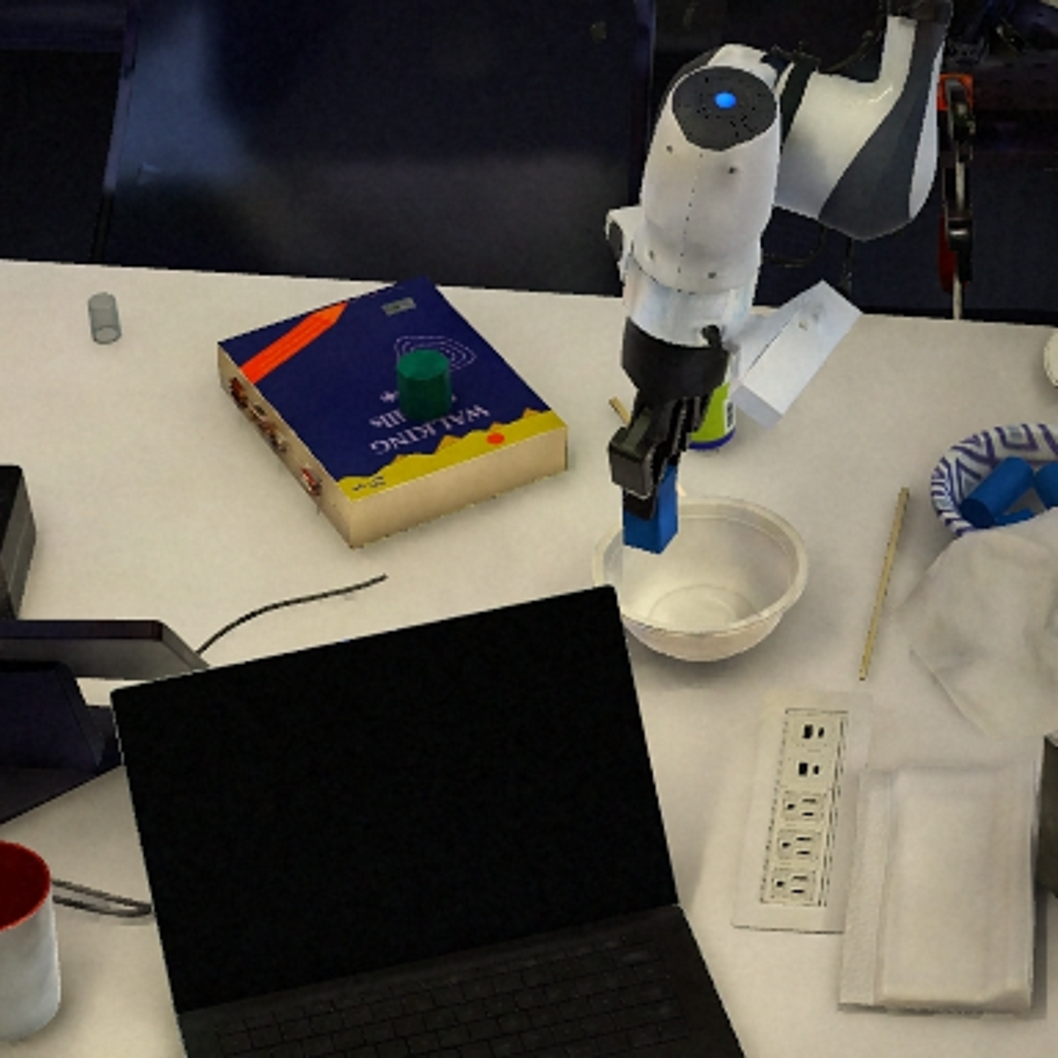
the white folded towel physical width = 0.12 m.
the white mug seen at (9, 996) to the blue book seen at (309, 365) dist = 0.70 m.
